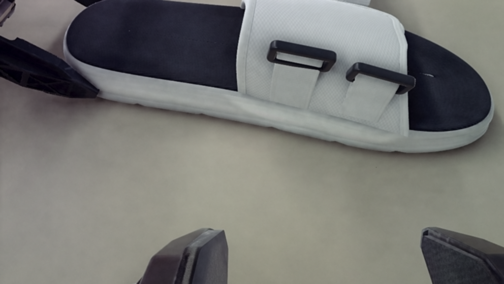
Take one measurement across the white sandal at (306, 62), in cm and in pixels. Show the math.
True size ≈ 26.8 cm
Opposite edges: (74, 18), (492, 98)
Size in the image = √((492 - 74)² + (98 - 18)²) = 426 px
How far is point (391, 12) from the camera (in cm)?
32.5
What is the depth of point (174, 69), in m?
0.239
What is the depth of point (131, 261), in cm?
19.3
